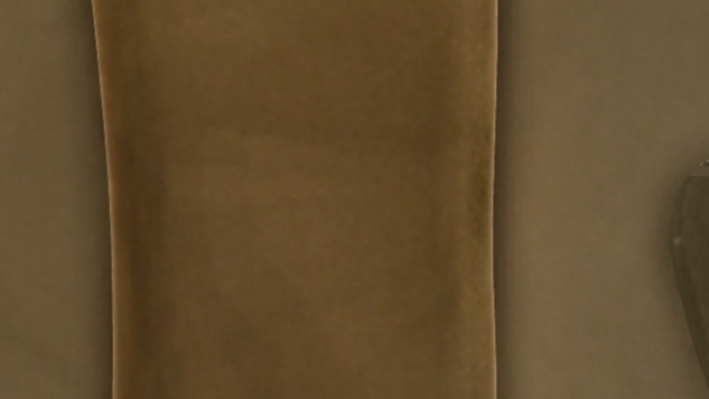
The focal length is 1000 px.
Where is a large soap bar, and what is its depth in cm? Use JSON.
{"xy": [364, 370], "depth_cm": 11.5}
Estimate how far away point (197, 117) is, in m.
0.111
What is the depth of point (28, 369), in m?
0.139
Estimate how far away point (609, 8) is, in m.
0.132
